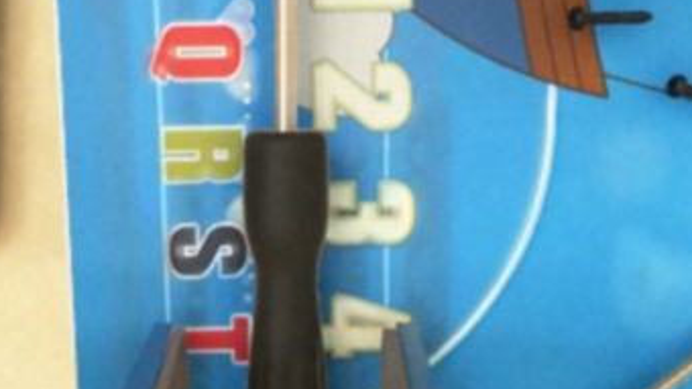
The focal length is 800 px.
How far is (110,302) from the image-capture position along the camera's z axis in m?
0.19

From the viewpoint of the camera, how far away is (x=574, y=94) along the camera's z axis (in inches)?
7.25

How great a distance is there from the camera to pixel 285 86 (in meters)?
0.17

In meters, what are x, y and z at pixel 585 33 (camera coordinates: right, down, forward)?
(0.054, -0.036, 0.182)

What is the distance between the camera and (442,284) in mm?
189

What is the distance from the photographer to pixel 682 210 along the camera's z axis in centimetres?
18.9

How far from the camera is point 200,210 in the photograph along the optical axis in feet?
0.60

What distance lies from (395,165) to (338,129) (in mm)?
16

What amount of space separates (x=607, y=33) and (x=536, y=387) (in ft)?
0.28

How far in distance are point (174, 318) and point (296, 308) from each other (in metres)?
0.03

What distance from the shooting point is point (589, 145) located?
0.19m

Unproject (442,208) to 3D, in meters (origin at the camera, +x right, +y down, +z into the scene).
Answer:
(0.022, 0.003, 0.186)

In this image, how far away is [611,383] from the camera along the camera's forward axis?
0.19m
